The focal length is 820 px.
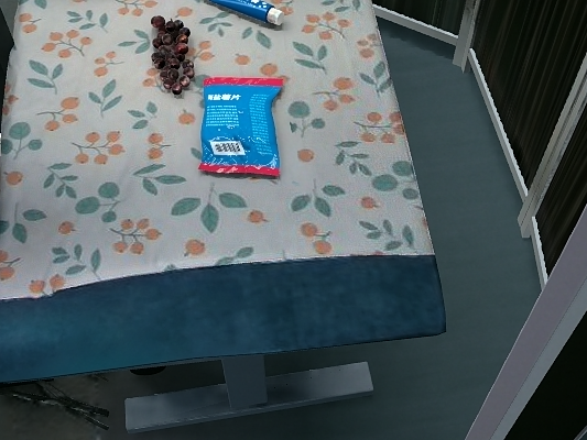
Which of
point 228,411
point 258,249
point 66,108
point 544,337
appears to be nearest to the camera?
point 544,337

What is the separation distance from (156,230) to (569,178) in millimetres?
929

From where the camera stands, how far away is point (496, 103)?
6.955ft

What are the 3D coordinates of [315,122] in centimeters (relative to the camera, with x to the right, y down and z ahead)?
(3.5, -15.4, 129.7)

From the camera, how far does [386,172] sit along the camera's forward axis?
4.079 ft

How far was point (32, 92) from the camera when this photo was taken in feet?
4.370

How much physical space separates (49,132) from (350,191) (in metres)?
0.479

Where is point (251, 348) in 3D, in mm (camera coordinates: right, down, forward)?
(-55, 170, 1086)

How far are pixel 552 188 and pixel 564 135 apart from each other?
154 millimetres

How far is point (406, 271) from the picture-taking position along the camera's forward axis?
1.149m

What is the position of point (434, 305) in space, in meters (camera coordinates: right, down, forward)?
(0.193, 0.117, 1.120)

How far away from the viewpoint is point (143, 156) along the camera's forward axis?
1260mm

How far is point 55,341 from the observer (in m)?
1.093

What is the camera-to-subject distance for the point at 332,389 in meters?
1.779

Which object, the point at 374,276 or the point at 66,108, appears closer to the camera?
the point at 374,276

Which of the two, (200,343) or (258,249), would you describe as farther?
(258,249)

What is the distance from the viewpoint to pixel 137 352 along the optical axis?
1084 millimetres

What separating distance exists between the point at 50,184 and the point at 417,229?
0.549 m

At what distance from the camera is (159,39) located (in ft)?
4.510

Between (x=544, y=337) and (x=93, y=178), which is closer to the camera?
(x=544, y=337)

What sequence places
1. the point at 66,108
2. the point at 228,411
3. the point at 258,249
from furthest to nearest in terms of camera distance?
the point at 228,411 > the point at 66,108 > the point at 258,249

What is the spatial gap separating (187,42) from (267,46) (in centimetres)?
13.2

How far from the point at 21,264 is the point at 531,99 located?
4.036 feet
